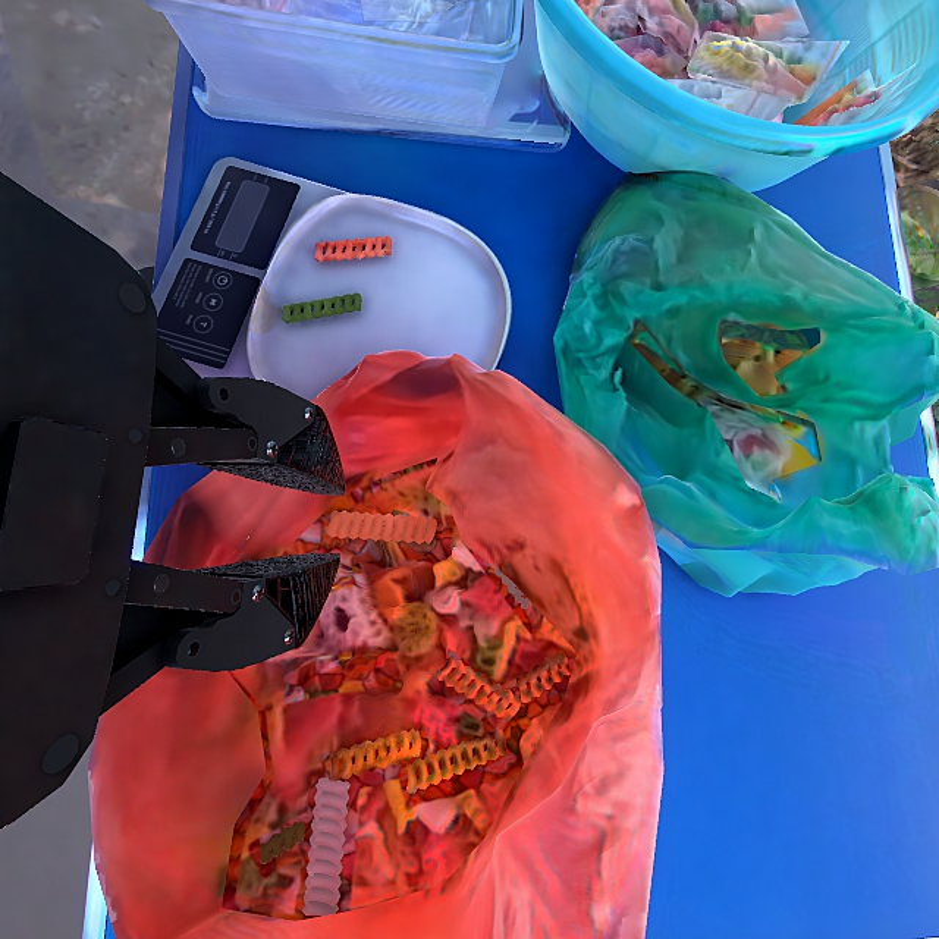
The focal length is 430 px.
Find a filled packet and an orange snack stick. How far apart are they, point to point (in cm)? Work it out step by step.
Filled packet: pixel (753, 72), depth ≈ 29.8 cm
Orange snack stick: pixel (405, 533), depth ≈ 23.6 cm
Difference in the image plane ≈ 38.6 cm
Depth difference = 29.8 - 23.6 = 6.2 cm
Total distance = √(difference in the image plane² + depth difference²) = √(38.6² + 6.2²) = 39.1 cm
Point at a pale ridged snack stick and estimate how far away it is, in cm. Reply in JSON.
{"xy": [335, 800], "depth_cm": 21.3}
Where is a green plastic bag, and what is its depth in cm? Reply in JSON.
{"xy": [873, 366], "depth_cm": 23.3}
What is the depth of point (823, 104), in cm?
31.3
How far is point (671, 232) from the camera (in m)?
0.283
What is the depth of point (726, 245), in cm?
27.2
